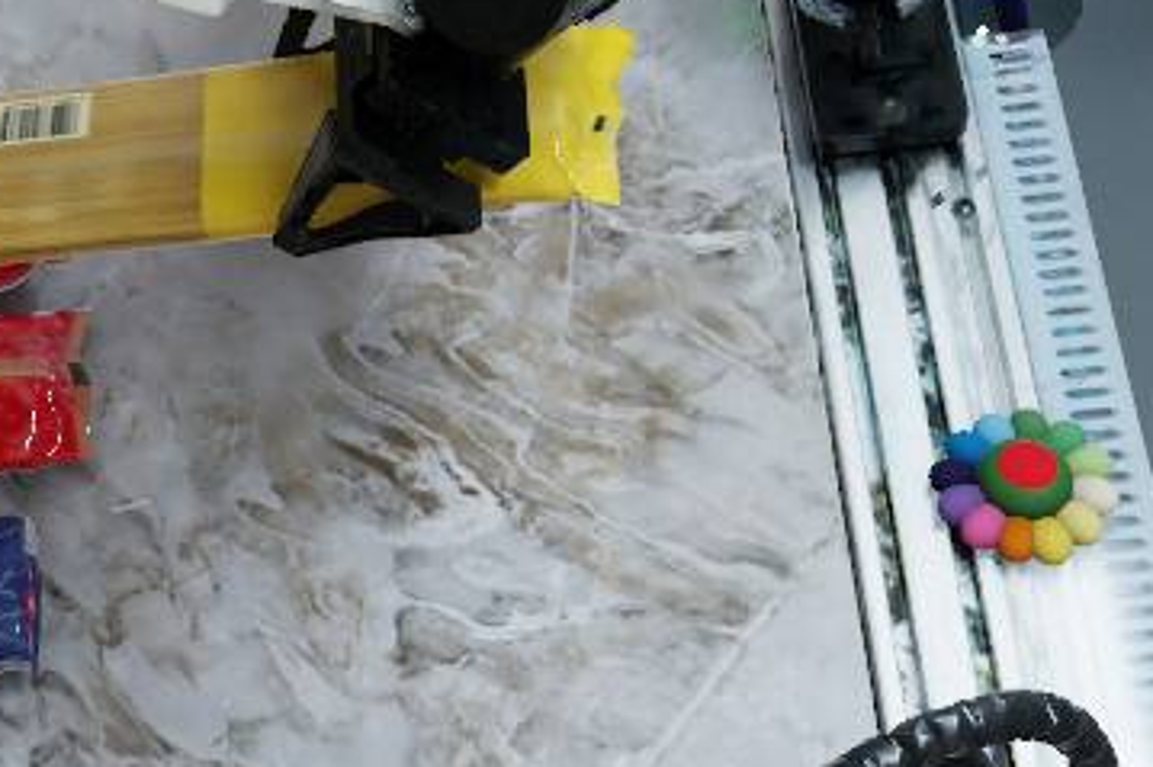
Query: What depth would a depth sensor at the camera report for the yellow pasta bag at (110, 158)? Answer in a sentence.
Result: I'd estimate 88.6 cm.
Query: Estimate the rainbow flower toy's real width, not how big it looks in the image. Tell me briefly.
Result: Roughly 6.9 cm.
Query: the depth at the rainbow flower toy? Tell me briefly.
Result: Around 98.6 cm.
